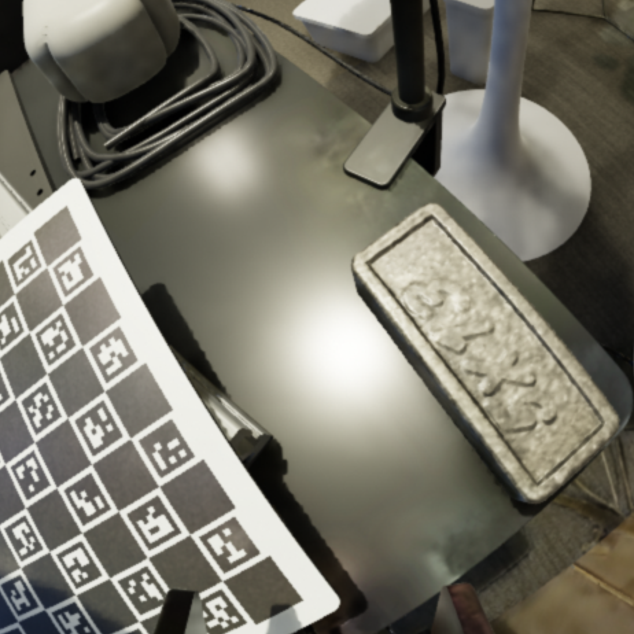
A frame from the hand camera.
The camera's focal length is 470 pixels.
depth of the black cable coil at 249,47 (centimeters) = 27.3
depth of point 266,269 (centimeters) = 23.5
depth of point 413,513 (centimeters) = 18.6
depth of the rectangular block at 511,362 (centimeters) = 17.1
depth of point 601,210 (centimeters) = 99.4
depth of point 144,594 (centimeters) = 14.2
the rectangular block at 511,362 distance from the black cable coil at 249,47 (centimeters) = 25.3
distance to point 468,83 minus distance to point 302,282 (centimeters) = 96.0
